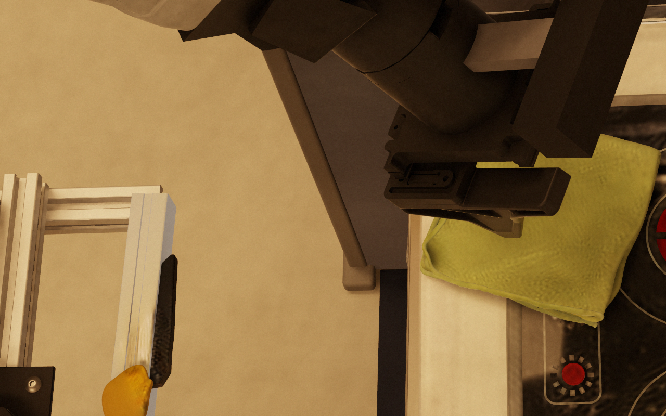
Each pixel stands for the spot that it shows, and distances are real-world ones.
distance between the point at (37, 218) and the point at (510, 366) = 26.4 centimetres
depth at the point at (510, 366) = 94.4 centimetres
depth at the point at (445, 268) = 96.7 centimetres
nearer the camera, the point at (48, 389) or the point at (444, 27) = the point at (444, 27)
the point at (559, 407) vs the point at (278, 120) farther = the point at (278, 120)
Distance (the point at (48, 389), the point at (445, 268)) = 21.7 centimetres
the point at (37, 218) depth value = 97.4 centimetres
